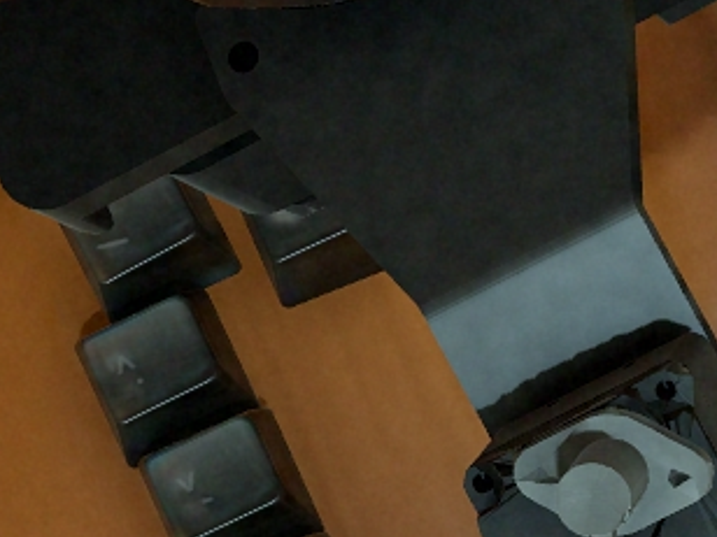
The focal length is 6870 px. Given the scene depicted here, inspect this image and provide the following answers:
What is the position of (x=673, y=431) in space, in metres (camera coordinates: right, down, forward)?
(0.031, 0.016, 0.675)

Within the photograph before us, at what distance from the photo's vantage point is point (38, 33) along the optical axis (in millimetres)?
726

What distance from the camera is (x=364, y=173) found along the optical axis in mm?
705

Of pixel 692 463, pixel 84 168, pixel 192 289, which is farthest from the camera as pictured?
pixel 192 289

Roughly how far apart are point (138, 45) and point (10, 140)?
17 mm

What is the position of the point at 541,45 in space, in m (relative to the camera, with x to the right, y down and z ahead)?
(0.019, -0.023, 0.700)

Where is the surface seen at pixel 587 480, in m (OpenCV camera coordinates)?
(0.022, 0.021, 0.665)

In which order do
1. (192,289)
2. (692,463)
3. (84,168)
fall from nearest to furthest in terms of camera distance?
1. (692,463)
2. (84,168)
3. (192,289)

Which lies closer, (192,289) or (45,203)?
(45,203)

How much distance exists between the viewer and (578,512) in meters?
0.67

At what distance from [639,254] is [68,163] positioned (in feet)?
0.22

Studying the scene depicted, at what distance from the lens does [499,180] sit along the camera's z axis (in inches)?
27.50

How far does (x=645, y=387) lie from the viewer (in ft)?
2.22

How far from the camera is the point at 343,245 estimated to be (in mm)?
860

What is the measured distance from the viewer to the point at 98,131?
28.38 inches

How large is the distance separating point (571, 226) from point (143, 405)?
166 millimetres

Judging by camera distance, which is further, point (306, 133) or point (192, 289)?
point (192, 289)

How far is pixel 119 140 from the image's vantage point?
720mm

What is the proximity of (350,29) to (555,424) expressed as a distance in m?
0.05

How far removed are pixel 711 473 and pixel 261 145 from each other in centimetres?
7.5

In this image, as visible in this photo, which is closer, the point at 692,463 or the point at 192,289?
the point at 692,463

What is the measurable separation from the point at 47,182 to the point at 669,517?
0.09 metres

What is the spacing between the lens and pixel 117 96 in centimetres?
72.1
